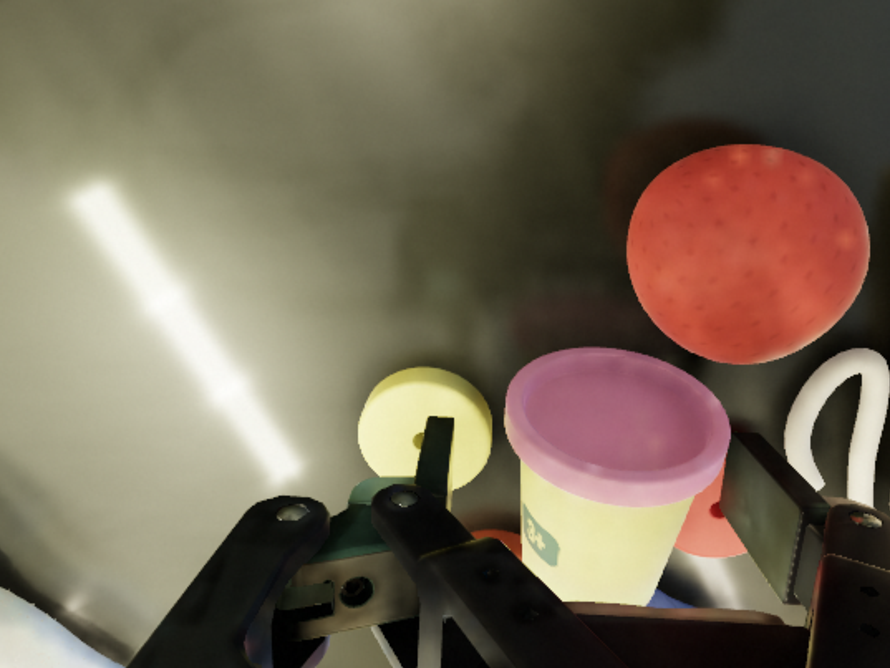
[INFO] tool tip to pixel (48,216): 15.2 centimetres
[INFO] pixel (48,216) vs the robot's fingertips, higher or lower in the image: higher
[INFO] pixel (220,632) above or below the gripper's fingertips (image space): below
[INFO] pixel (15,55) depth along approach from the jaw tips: 1.0 centimetres
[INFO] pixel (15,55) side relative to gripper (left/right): left
